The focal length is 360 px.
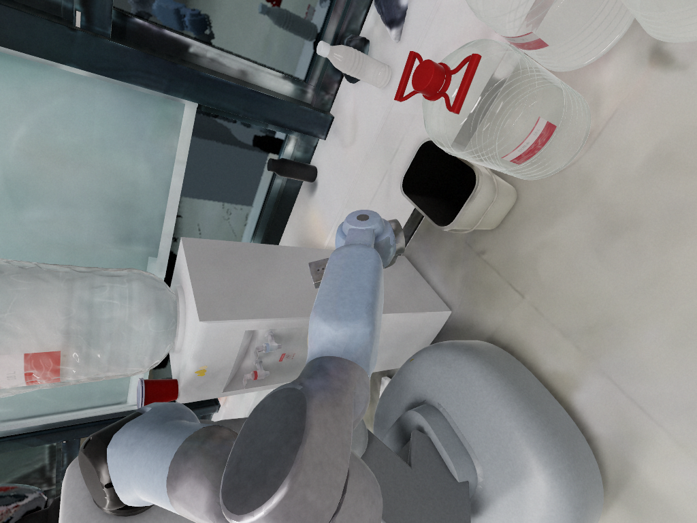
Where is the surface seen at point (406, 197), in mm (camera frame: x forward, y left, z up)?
(1158, -183, 205)

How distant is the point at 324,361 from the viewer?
1.158 ft

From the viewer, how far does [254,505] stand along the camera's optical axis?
0.235m

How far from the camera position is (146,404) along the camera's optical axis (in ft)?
2.782

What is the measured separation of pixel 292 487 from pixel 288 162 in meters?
1.139

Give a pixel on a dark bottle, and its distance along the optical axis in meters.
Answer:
(299, 167), 1.271 meters

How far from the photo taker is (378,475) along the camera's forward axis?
0.743 meters

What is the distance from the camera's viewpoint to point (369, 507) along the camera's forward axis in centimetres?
27.5

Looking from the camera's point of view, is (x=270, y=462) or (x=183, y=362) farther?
(x=183, y=362)

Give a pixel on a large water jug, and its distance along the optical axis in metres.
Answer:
[111, 306], 0.757 metres

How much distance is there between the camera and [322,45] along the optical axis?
0.892 metres

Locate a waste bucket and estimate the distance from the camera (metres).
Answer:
(432,184), 1.235 metres

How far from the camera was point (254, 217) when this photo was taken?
1470mm

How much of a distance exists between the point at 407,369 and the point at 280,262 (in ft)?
1.586

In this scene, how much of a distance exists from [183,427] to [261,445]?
0.196m

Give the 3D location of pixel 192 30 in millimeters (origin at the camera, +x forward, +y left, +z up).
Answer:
(997, 426, 632)

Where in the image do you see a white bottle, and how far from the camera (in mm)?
[382,72], 984 mm

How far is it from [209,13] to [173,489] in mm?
1118

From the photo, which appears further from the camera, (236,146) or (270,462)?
(236,146)

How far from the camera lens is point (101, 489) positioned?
44.2cm

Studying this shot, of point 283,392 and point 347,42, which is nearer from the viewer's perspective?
point 283,392
